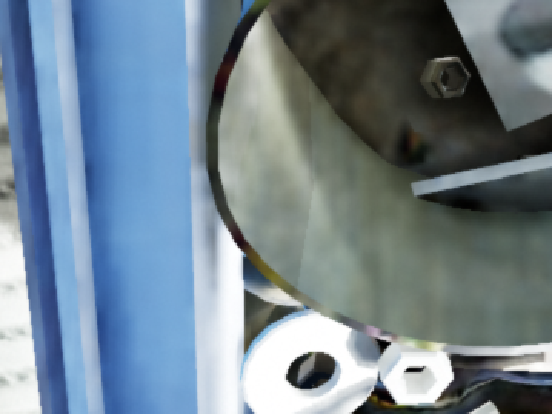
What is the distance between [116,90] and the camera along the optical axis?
10.9 centimetres

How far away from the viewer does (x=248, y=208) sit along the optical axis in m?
0.13

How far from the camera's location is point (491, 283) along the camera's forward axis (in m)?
0.16

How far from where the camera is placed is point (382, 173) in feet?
0.59

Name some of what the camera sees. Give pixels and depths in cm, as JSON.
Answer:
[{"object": "large metal washer", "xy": [319, 408], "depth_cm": 19.6}]

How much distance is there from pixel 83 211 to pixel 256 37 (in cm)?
5.9

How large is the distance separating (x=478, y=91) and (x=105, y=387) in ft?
0.28

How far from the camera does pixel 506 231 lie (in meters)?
0.18

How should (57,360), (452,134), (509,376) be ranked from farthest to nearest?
1. (509,376)
2. (452,134)
3. (57,360)

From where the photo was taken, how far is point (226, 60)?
0.377 ft

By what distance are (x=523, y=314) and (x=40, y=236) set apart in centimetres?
6.6

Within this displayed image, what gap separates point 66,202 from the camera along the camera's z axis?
104 mm

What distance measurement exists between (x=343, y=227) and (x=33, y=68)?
58 mm

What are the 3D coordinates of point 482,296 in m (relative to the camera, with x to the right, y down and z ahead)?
(0.026, 0.011, 0.159)

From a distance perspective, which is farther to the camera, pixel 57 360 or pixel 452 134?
pixel 452 134

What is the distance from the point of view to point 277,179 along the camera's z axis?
0.15m

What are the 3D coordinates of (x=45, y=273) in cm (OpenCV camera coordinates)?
(-2.3, 0.6, 12.2)
